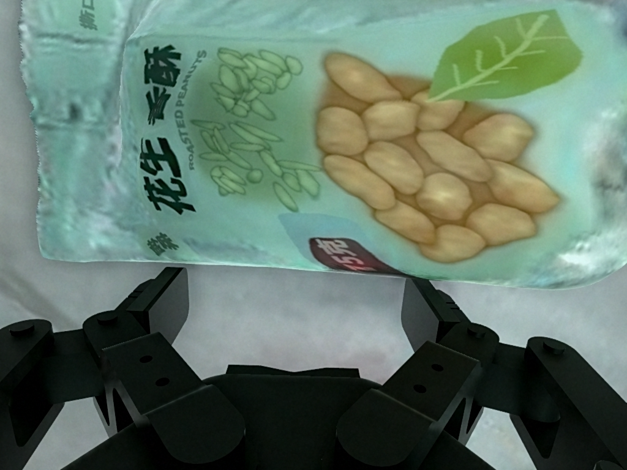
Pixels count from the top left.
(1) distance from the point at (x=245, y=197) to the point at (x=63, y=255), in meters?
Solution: 0.082m
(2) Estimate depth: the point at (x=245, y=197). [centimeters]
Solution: 11.4cm
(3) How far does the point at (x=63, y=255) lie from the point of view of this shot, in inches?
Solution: 5.6in
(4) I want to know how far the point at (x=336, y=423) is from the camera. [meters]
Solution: 0.072m
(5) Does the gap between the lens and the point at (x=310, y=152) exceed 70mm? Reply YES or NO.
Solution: YES
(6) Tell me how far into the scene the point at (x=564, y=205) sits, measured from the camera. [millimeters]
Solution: 120mm
